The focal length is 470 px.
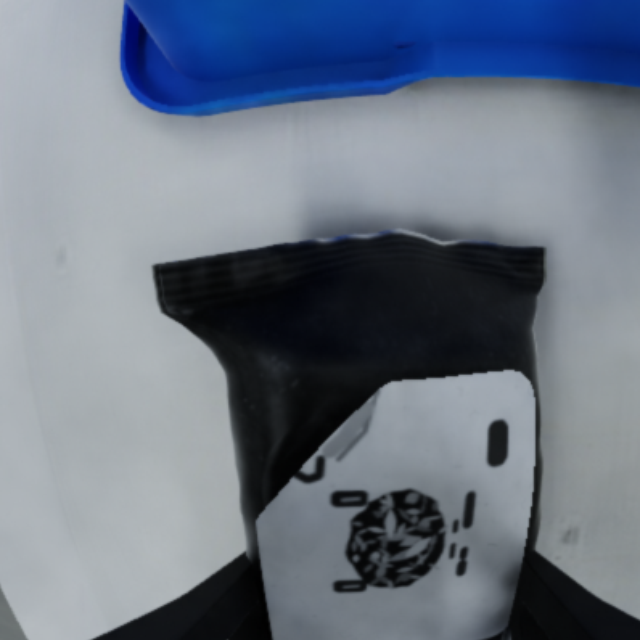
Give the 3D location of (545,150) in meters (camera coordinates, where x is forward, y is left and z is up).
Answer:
(0.107, -0.056, 0.045)

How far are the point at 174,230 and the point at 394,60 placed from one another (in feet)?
0.249

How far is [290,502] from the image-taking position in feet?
0.248

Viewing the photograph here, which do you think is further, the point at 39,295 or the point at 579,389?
the point at 39,295

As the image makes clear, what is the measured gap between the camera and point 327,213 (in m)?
0.122

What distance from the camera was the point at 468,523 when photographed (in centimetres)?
7.8

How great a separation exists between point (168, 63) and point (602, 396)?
0.156m

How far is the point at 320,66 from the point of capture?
0.374 feet

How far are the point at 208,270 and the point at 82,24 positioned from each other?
0.126 metres

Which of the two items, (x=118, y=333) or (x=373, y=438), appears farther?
(x=118, y=333)

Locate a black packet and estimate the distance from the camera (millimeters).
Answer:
(441, 351), 81 millimeters

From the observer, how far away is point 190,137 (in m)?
0.129

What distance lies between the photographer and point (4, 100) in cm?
14.5

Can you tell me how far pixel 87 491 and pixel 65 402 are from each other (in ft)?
0.112

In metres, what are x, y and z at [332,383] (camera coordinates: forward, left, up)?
(0.075, -0.002, -0.010)

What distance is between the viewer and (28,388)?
15.6cm

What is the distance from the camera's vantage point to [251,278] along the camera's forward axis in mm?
91
